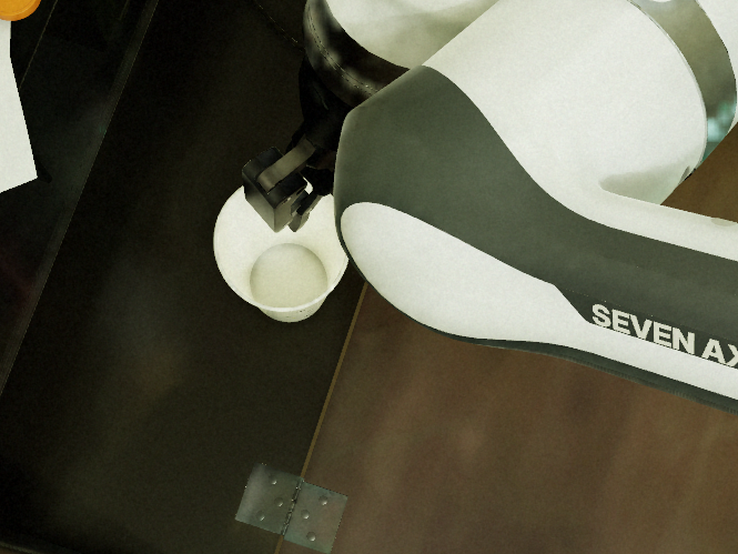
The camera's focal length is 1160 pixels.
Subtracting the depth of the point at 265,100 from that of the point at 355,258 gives -0.470 m.
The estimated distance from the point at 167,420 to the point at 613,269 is 0.538 m.
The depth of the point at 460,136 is 0.362 m.
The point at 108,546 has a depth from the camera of 0.797 m.
